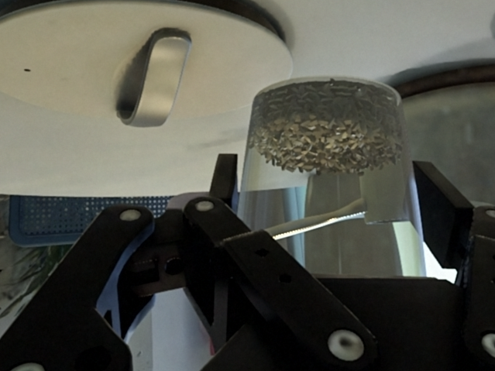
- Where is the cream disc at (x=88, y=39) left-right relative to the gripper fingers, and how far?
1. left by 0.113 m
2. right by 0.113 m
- 1
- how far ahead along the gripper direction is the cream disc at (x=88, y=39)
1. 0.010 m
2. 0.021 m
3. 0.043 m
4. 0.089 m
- 4
